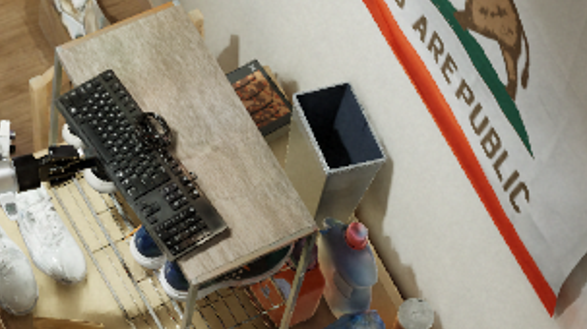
The breadth of the black keyboard at 181,200 is about 0.15 m.
